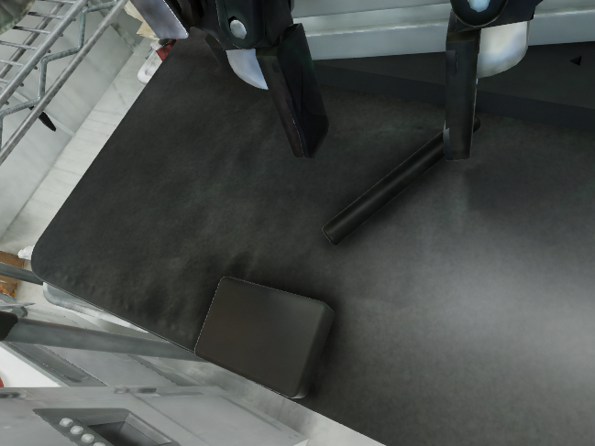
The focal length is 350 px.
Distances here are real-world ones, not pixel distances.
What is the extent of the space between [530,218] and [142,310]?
17.6cm

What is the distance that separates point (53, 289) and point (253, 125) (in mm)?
876

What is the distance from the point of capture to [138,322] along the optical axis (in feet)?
0.571

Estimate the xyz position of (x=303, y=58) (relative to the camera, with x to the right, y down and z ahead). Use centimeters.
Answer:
(0.4, -5.3, 12.0)

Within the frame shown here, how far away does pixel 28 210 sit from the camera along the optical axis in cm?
147.7

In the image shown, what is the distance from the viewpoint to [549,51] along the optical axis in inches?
5.67

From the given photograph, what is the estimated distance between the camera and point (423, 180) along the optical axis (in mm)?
155

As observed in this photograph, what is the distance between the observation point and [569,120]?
13.6cm

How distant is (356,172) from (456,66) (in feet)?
0.276

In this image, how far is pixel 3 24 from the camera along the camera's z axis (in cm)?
39.8

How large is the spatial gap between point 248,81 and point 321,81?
3.37 inches

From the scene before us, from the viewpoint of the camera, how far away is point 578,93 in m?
0.131

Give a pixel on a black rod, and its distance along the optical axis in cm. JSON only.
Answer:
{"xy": [342, 223], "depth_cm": 14.8}

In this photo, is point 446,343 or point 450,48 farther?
point 446,343

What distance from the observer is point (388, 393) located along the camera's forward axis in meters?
0.124

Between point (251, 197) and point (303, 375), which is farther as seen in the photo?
point (251, 197)

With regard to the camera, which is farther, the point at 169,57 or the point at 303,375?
the point at 169,57

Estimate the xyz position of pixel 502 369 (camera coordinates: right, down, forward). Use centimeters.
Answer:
(7.4, 5.3, 11.3)
